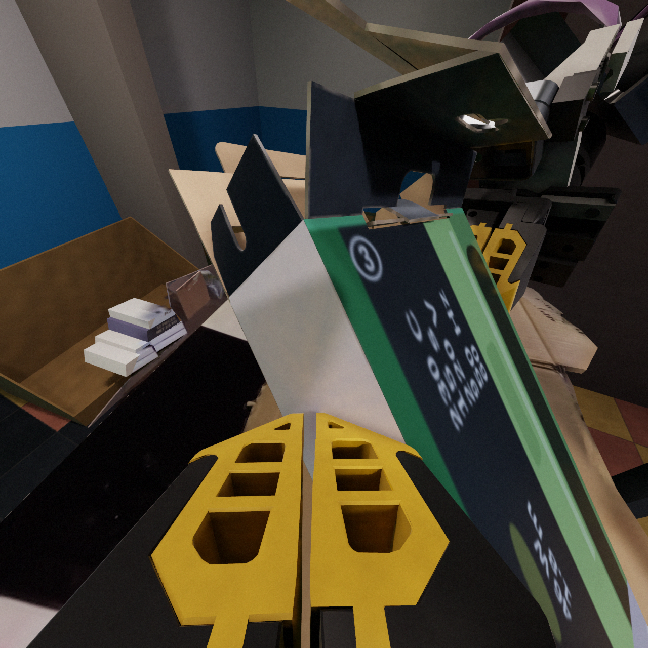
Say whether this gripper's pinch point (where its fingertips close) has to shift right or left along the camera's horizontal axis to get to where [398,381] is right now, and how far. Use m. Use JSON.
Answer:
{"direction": "right", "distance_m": 0.026}

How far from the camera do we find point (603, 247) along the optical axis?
3.171 feet

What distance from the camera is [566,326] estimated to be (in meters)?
0.49

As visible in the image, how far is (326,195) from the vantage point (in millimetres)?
68

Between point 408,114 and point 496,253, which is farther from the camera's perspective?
point 496,253

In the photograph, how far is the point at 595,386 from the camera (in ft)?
4.34

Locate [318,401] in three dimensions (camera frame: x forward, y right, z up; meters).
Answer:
(0.088, -0.002, -0.027)

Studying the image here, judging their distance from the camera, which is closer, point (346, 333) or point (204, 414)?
point (346, 333)

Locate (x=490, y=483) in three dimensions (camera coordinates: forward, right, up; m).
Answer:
(0.087, 0.056, -0.054)

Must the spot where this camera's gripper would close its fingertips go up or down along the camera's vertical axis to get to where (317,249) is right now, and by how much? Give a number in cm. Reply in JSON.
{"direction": "up", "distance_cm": 5.4}

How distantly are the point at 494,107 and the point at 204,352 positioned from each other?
1.431 ft

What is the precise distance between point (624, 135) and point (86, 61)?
192.3cm

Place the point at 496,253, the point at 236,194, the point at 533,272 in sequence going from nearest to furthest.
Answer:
the point at 236,194
the point at 496,253
the point at 533,272

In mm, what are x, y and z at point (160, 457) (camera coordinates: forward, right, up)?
(300, -192, -157)

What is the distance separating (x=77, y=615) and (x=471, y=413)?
0.334 ft

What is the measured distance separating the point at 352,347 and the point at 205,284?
1.44 meters

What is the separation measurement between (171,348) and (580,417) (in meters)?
1.48

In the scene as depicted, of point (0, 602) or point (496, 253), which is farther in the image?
point (0, 602)

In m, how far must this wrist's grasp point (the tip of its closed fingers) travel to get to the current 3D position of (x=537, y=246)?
0.17

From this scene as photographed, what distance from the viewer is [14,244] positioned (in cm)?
126.7

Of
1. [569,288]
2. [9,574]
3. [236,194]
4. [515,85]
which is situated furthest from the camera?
[569,288]

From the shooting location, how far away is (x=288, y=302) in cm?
8.1

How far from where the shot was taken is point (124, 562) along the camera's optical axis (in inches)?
1.35

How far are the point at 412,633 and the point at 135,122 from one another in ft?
6.11

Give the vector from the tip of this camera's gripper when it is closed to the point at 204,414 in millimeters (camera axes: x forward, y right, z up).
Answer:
(249, -155, -86)

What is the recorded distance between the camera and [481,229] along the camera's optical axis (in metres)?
0.17

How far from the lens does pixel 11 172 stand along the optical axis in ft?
3.93
